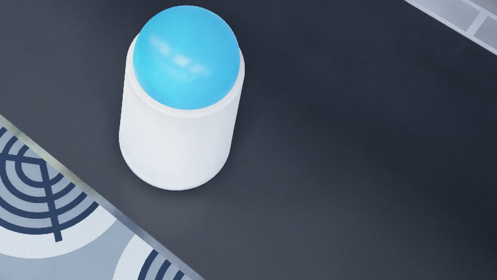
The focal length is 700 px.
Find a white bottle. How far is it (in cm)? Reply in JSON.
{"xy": [202, 100], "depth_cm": 17.0}
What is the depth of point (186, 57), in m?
0.166
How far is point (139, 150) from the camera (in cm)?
19.6
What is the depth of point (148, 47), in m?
0.170
